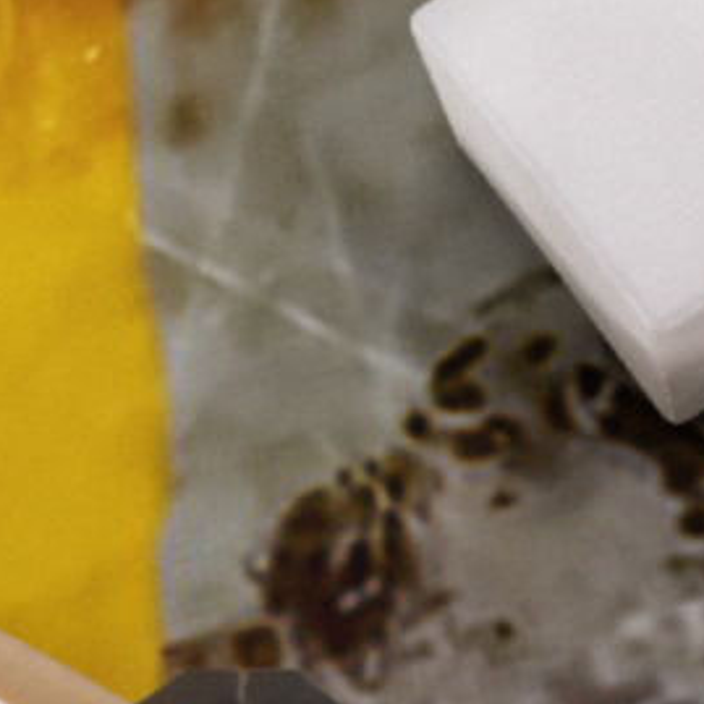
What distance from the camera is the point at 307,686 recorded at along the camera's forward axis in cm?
9.3

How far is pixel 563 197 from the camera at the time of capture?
0.268 metres

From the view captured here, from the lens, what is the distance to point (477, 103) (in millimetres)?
282

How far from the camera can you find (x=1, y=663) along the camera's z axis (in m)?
0.227

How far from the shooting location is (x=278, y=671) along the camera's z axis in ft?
0.317

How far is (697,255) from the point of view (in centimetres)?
25.7

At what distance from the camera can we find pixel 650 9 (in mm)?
278
